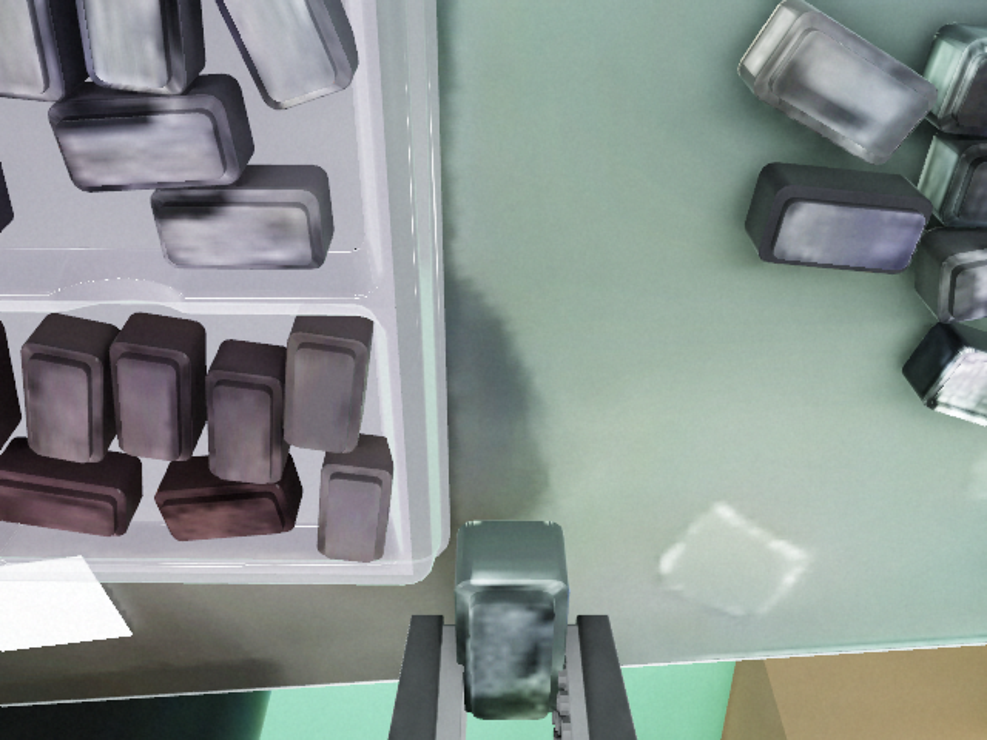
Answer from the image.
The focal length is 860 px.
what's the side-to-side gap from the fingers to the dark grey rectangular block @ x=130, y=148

I'd say 5.7cm left.

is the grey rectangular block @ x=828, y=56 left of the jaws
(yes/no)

No.

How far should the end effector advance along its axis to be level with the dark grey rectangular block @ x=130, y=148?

Still 4.9cm.

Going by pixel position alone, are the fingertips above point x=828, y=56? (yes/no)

No.

